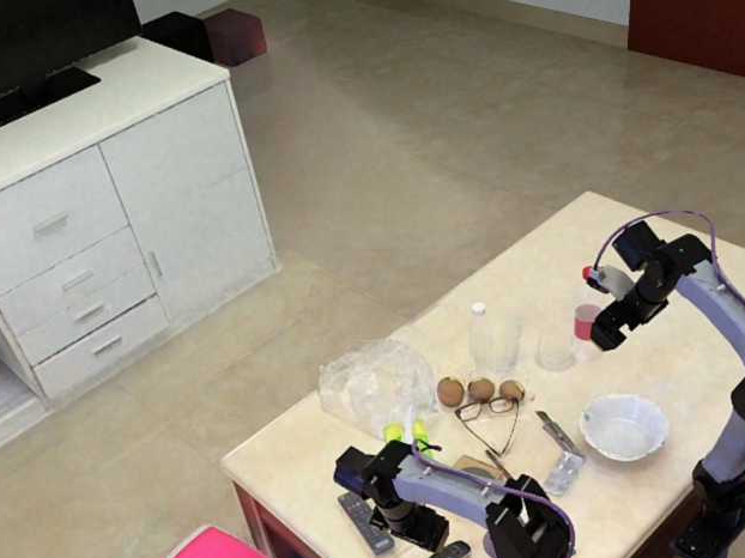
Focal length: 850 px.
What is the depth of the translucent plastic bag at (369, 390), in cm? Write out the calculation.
Actual span ≈ 26.4 cm
Opposite edges: (325, 412), (430, 361)
Span in the image = √((430 − 325)² + (412 − 361)²) = 117 px
Depth = focal length × actual span ÷ span in the image = 850 × 26.4 ÷ 117 = 191.8 cm
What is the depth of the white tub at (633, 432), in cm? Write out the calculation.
Actual span ≈ 17.7 cm
Opposite edges: (579, 427), (669, 427)
Span in the image = 669 − 579 = 90 px
Depth = focal length × actual span ÷ span in the image = 850 × 17.7 ÷ 90 = 167.2 cm
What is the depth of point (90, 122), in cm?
246.4
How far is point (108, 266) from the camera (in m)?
2.623
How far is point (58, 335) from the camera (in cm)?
259.9
